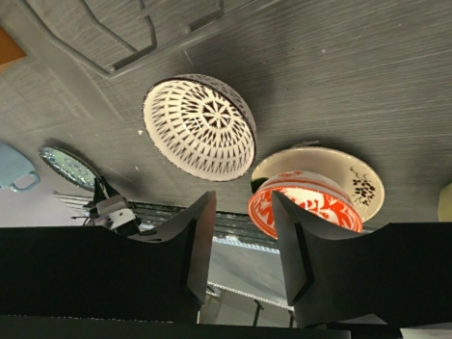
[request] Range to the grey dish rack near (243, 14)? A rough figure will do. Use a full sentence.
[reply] The grey dish rack appears at a camera distance of 3 inches.
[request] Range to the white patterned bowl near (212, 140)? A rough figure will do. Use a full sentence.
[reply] The white patterned bowl near (212, 140) appears at a camera distance of 9 inches.
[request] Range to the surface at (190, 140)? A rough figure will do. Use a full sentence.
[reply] The surface at (190, 140) appears at a camera distance of 9 inches.
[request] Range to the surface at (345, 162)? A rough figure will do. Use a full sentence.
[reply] The surface at (345, 162) appears at a camera distance of 8 inches.
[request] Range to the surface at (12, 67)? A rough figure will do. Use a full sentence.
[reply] The surface at (12, 67) appears at a camera distance of 12 inches.
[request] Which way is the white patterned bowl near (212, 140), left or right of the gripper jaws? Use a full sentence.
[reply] To reach the white patterned bowl near (212, 140), the hand has to go left.
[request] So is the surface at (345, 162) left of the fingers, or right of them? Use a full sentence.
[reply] Relative to the gripper, the surface at (345, 162) is on the right.
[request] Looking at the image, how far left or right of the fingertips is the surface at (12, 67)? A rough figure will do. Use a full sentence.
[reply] The left-right offset of the surface at (12, 67) with respect to the end effector is 14 inches left.
